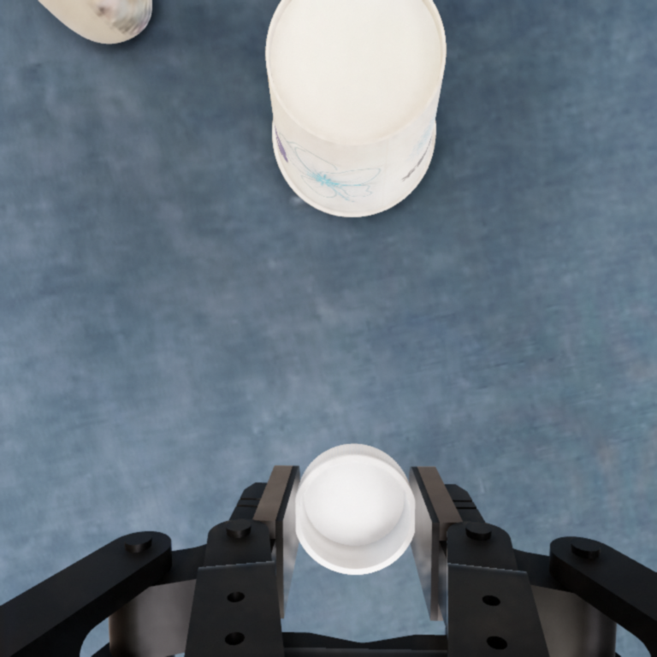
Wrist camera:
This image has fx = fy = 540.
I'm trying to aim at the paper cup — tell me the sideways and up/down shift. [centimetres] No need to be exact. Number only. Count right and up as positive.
[1, 12]

